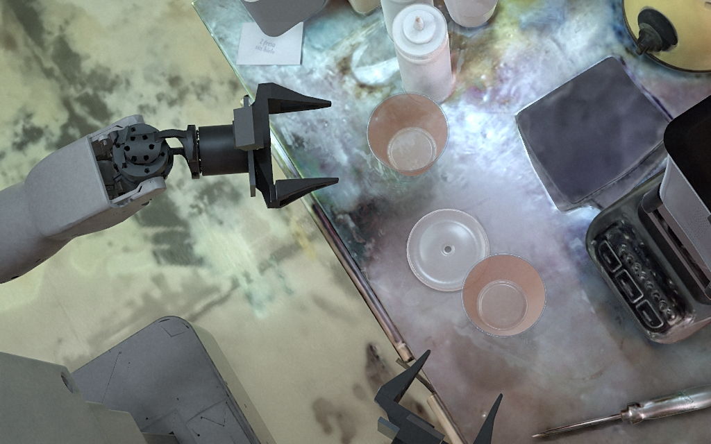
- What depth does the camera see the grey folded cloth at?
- Approx. 1.53 meters
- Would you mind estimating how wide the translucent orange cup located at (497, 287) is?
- Approx. 0.10 meters
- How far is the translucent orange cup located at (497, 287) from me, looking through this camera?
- Approx. 1.52 meters
